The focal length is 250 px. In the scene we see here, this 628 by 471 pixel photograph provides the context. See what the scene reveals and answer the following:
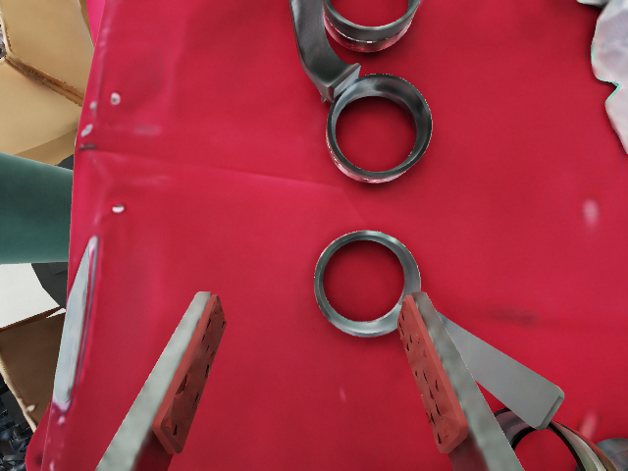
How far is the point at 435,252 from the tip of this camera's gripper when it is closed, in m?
0.131

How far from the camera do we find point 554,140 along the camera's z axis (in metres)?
0.187

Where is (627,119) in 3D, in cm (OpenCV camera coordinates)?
(22.9, -8.5, 18.2)

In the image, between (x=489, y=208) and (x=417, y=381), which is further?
(x=489, y=208)

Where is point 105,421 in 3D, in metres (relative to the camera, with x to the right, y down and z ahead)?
(-0.152, 0.135, 0.181)

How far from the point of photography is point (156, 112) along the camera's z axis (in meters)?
0.191

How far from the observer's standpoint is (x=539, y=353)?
183mm

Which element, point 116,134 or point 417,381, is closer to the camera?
point 417,381

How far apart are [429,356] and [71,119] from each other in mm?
1001

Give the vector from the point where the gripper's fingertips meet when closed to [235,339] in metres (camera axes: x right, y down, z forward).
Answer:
(-0.057, 0.049, 0.091)

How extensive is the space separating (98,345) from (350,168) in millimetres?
224

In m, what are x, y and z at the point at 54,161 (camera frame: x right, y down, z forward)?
(-0.935, -0.267, 0.899)

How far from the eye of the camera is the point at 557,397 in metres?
0.103

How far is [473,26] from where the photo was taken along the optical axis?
0.190 meters

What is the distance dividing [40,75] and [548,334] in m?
1.004

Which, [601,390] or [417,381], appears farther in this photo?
[601,390]

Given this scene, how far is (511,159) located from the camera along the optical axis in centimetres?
18.7

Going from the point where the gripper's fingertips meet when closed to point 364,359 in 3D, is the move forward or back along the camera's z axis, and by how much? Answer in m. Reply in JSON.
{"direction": "forward", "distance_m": 0.092}

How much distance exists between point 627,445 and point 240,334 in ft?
0.925

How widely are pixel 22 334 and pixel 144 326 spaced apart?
2.251ft

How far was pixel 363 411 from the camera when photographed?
18.4 centimetres

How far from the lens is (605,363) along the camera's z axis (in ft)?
0.599

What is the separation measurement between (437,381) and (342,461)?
175mm

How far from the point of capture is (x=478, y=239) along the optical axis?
0.186 metres

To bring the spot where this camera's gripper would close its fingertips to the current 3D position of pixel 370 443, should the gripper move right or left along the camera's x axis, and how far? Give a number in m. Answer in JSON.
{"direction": "right", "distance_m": 0.042}
